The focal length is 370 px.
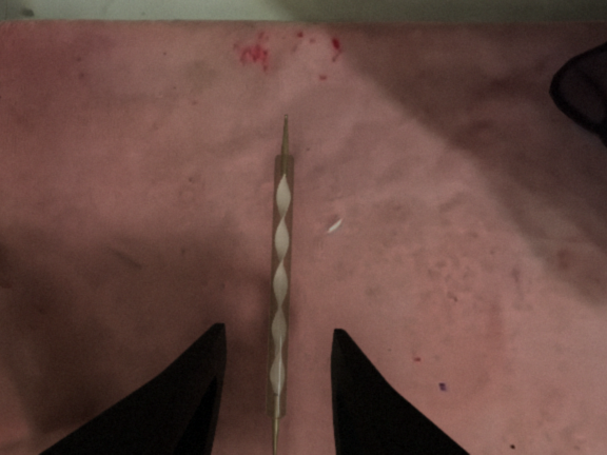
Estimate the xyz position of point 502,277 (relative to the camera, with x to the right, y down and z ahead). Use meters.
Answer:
(0.075, 0.019, 0.147)

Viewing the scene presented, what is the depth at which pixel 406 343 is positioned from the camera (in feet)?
0.47

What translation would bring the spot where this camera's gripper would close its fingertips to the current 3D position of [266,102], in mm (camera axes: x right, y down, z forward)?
(-8, -85, 37)

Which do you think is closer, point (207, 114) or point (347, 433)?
point (347, 433)

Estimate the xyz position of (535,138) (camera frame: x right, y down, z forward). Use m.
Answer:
(0.091, -0.035, 0.152)

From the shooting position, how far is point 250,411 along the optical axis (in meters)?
0.14

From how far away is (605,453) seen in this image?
142 millimetres

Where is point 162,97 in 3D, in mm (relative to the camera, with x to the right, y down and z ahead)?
(-58, -53, 150)

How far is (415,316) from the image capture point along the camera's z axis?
145mm

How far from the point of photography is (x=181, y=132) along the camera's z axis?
14.9 cm

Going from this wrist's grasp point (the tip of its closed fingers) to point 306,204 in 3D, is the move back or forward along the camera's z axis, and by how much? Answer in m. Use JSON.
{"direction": "forward", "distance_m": 0.034}

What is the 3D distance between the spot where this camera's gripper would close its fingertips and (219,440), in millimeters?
57

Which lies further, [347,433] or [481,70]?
[481,70]

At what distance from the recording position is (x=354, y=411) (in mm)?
79

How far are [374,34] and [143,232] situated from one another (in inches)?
4.82

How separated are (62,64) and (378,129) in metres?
0.13

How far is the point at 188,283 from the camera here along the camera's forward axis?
144 mm

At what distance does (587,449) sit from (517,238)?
0.260ft

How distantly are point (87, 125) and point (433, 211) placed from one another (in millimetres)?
143

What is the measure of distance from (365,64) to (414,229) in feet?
0.23

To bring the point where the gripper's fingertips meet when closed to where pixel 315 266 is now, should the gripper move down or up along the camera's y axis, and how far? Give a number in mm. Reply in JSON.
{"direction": "up", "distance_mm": 19}

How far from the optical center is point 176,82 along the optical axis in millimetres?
151

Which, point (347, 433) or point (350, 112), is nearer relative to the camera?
point (347, 433)

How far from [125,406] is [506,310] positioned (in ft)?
0.44

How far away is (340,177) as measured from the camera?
0.489ft
